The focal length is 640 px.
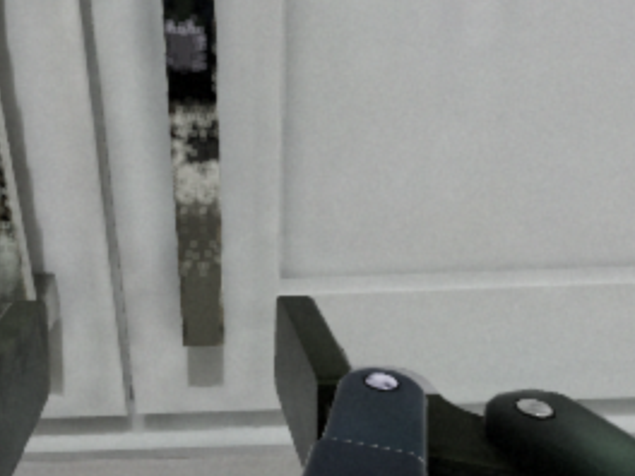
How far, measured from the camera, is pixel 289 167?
22.2cm

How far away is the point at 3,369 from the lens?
3.93 inches

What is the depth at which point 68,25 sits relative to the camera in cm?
17.3

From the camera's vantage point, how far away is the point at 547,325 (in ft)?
0.87

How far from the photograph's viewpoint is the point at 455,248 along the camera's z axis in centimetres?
25.2

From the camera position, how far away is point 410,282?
0.25 metres

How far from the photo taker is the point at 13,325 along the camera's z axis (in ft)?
0.36

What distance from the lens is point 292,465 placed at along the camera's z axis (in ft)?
2.42
